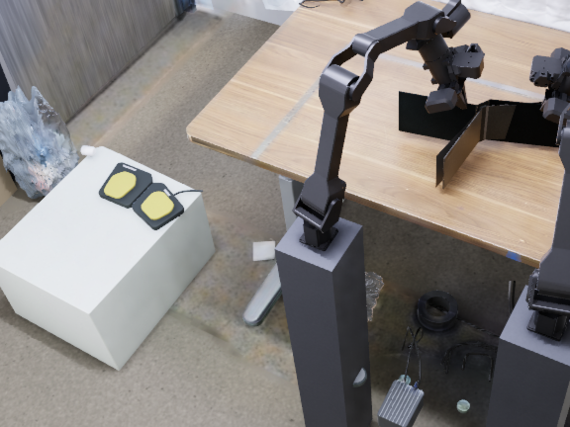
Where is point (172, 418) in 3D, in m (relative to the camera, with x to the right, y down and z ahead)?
(-0.339, 0.620, 2.568)

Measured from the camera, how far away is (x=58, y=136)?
3025 mm

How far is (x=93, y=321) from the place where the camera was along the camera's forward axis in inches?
98.61

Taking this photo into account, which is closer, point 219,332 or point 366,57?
point 366,57

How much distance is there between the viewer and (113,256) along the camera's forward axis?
2611mm

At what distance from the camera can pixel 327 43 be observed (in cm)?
228.9

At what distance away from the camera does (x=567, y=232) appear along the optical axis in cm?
154.7

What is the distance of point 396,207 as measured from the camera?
188.0 centimetres

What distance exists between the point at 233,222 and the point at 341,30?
0.978 m

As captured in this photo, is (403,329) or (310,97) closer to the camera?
(310,97)

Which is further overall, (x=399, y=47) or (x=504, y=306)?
(x=504, y=306)

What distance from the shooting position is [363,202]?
1918mm

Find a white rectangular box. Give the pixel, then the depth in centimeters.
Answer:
(120, 249), 262.7 centimeters

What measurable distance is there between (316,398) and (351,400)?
0.311 feet

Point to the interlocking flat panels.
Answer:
(475, 126)

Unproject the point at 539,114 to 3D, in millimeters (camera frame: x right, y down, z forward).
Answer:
(551, -215, 1871)

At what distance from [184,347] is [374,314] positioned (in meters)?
0.618

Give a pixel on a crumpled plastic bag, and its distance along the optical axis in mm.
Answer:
[25, 142], 2970 mm

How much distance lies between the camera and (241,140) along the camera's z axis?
81.57 inches

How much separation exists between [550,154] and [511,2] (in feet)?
1.710
